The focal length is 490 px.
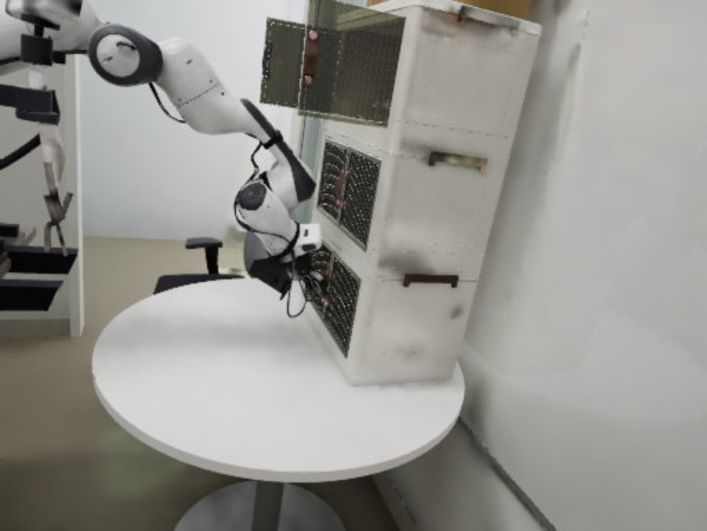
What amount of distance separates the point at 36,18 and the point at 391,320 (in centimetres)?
81.3

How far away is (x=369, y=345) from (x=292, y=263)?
0.258 m

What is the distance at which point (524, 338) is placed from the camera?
1.123 m

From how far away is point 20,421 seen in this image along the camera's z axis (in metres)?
1.859

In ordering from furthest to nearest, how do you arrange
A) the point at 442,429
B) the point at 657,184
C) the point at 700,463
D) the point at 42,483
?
the point at 42,483
the point at 442,429
the point at 657,184
the point at 700,463

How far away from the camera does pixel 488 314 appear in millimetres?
1244

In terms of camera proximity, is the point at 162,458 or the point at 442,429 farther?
the point at 162,458

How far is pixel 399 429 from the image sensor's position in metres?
1.011

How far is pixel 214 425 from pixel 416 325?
0.486 metres

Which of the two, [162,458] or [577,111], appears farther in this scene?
[162,458]

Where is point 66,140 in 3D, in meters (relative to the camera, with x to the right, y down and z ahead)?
(-1.265, -0.552, 2.153)

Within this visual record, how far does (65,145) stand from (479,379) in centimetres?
201.2

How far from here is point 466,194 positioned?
41.54 inches

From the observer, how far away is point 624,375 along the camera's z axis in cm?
88.5

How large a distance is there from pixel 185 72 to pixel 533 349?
3.059ft

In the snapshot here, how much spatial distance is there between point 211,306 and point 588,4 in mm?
1176

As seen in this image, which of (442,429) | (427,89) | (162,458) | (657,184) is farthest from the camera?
(162,458)

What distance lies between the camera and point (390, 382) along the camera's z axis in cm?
116.5

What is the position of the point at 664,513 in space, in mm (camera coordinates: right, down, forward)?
(517, 412, 810)

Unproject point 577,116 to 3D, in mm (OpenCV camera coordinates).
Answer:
(459, -304, 998)

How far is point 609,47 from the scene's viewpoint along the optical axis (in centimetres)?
93.2

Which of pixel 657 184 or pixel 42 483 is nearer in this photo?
pixel 657 184

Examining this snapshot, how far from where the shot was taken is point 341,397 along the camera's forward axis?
108.6cm
